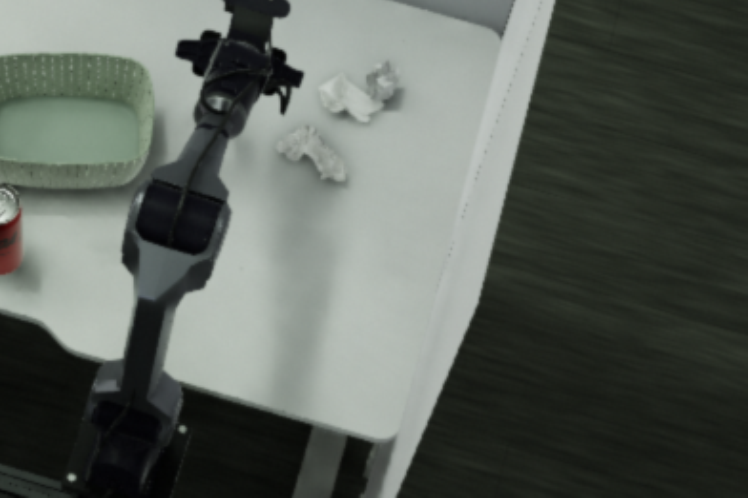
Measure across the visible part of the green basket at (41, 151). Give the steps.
True span ~ 16.8 cm
Edge pixels: (64, 51), (64, 188)
Apparent span = 188 - 51 = 137 px
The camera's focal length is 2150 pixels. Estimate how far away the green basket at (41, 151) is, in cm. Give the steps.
Depth = focal length * true span / apparent span = 2150 * 16.8 / 137 = 263.6 cm
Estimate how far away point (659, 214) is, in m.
3.551
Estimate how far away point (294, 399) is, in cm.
255.7
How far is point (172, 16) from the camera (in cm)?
278.0
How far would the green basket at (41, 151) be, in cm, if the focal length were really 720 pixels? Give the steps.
Depth = focal length * true span / apparent span = 720 * 16.8 / 137 = 88.3 cm
